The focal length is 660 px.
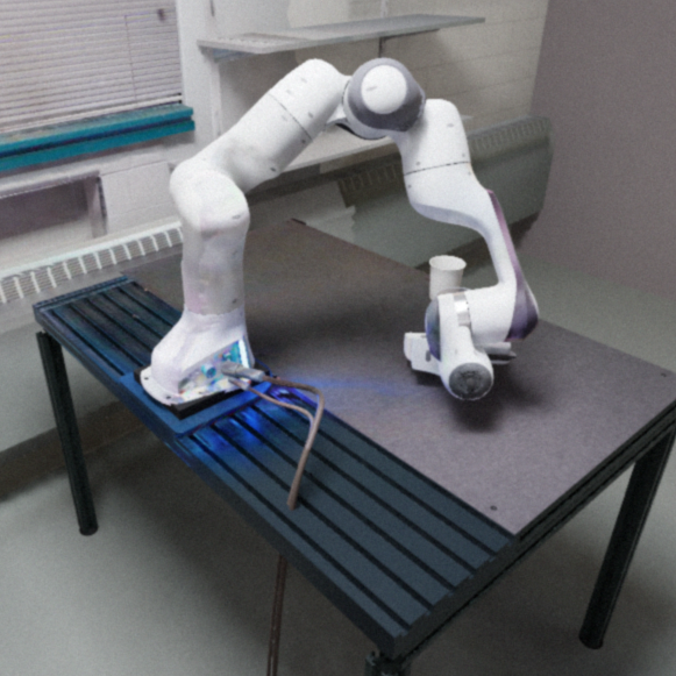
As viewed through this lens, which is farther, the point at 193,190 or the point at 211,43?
the point at 211,43

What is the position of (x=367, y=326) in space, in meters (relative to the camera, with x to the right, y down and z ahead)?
(0.059, -0.028, 1.493)

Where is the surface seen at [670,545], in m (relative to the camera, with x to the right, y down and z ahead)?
(0.945, 0.593, 2.028)

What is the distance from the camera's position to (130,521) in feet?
6.498

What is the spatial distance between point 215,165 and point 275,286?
1.894 feet

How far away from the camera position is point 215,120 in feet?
6.921

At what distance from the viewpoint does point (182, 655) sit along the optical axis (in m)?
1.617

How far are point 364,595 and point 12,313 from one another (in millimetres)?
1280

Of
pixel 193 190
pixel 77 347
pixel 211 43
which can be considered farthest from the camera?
pixel 211 43

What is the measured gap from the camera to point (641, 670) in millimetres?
1676

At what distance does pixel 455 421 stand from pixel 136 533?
1.181 metres

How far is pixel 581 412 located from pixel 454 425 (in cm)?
23.7

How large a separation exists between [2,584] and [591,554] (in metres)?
1.657

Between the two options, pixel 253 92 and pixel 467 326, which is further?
pixel 253 92

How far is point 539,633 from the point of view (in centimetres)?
174.4

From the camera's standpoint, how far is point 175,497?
6.824 feet

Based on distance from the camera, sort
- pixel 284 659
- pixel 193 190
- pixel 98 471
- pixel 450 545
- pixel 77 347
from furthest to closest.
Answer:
1. pixel 98 471
2. pixel 284 659
3. pixel 77 347
4. pixel 193 190
5. pixel 450 545

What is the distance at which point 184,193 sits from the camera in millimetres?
1050

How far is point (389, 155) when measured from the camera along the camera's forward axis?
282.0 centimetres

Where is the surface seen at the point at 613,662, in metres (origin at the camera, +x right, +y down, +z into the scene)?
(0.655, 0.781, 1.689)

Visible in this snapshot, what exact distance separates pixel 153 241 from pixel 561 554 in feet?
4.947

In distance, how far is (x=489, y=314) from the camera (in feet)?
3.670

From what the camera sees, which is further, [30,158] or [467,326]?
[30,158]
